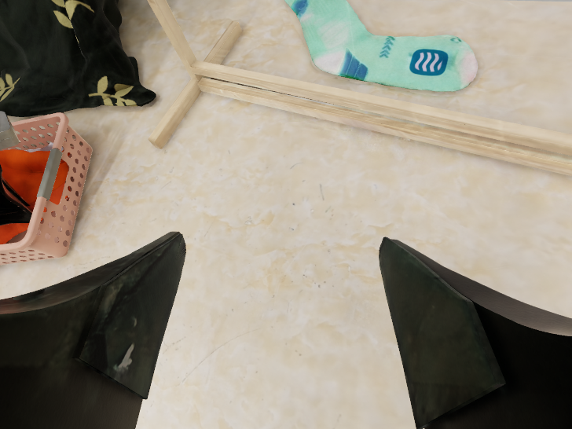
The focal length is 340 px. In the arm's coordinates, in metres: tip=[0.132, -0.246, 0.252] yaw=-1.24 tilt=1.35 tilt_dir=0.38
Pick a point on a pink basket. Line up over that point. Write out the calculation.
Pink basket: pixel (42, 232)
Going straight down, the gripper lands at: (327, 318)
Error right in the image ~ -0.361 m
Error up in the image ~ 0.095 m
Image right, in the arm's axes = (cos(yaw), sin(yaw)) = (cos(-1.24), sin(-1.24)) = (0.325, -0.946)
Image up, in the arm's axes = (-sin(yaw), cos(yaw)) = (0.946, 0.325)
Move = error right * image right + error up * image up = -0.361 * (0.325, -0.946) + 0.095 * (0.946, 0.325) = (-0.027, 0.372) m
Target = tip + move = (0.132, -0.246) + (-0.027, 0.372) = (0.105, 0.126) m
Length of the move = sqrt((-0.027)**2 + 0.372**2) = 0.373 m
Lined up before moving (within 0.02 m)? 0.373 >= 0.02, so no
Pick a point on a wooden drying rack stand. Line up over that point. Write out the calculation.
Wooden drying rack stand: pixel (456, 137)
Going straight down, the gripper lands at: (327, 318)
Error right in the image ~ 0.162 m
Error up in the image ~ 0.207 m
Image right, in the arm's axes = (cos(yaw), sin(yaw)) = (cos(-1.24), sin(-1.24)) = (0.325, -0.946)
Image up, in the arm's axes = (-sin(yaw), cos(yaw)) = (0.946, 0.325)
Move = error right * image right + error up * image up = 0.162 * (0.325, -0.946) + 0.207 * (0.946, 0.325) = (0.248, -0.086) m
Target = tip + move = (0.132, -0.246) + (0.248, -0.086) = (0.380, -0.332) m
Length of the move = sqrt(0.248**2 + (-0.086)**2) = 0.262 m
Lined up before moving (within 0.02 m)? 0.262 >= 0.02, so no
